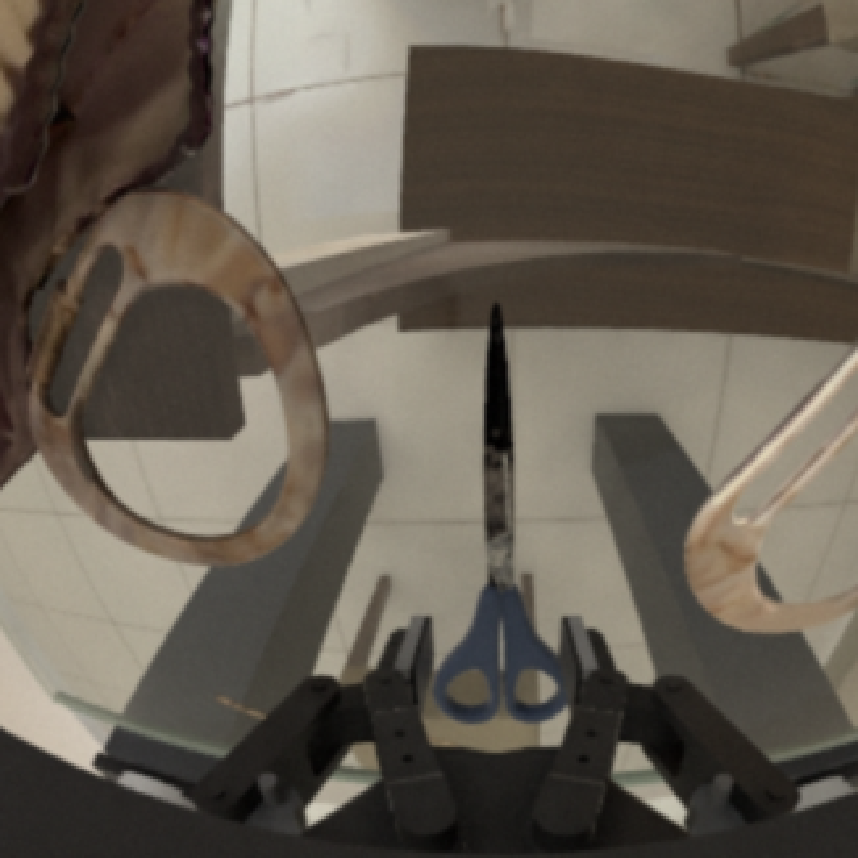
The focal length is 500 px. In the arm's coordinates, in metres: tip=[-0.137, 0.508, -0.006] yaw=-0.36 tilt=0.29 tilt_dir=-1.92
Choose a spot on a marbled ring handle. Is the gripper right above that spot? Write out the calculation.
Marbled ring handle: pixel (722, 577)
Going straight down, the gripper lands at: (496, 595)
Error right in the picture ≈ 0.097 m
Error up in the picture ≈ 0.003 m
Picture right, in the arm's axes = (cos(yaw), sin(yaw)) = (cos(-0.36), sin(-0.36)) = (0.936, -0.352)
Picture up, in the arm's axes = (-sin(yaw), cos(yaw)) = (0.352, 0.936)
Move = error right × picture right + error up × picture up = 0.097 × (0.936, -0.352) + 0.003 × (0.352, 0.936) = (0.092, -0.031) m
Goal = tip + move = (-0.137, 0.508) + (0.092, -0.031) = (-0.045, 0.477) m
Distance to move = √(0.092² + (-0.031)²) = 0.097 m
Lined up (within 0.02 m)? 0.097 ≥ 0.02, so no
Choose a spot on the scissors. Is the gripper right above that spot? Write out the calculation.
Scissors: pixel (485, 630)
Going straight down, the gripper lands at: (496, 595)
Error right in the picture ≈ -0.005 m
Error up in the picture ≈ -0.021 m
Picture right, in the arm's axes = (cos(yaw), sin(yaw)) = (cos(-0.36), sin(-0.36)) = (0.936, -0.352)
Picture up, in the arm's axes = (-sin(yaw), cos(yaw)) = (0.352, 0.936)
Move = error right × picture right + error up × picture up = -0.005 × (0.936, -0.352) + (-0.021) × (0.352, 0.936) = (-0.012, -0.018) m
Goal = tip + move = (-0.137, 0.508) + (-0.012, -0.018) = (-0.149, 0.490) m
Distance to move = √((-0.012)² + (-0.018)²) = 0.022 m
Lined up (within 0.02 m)? 0.022 ≥ 0.02, so no
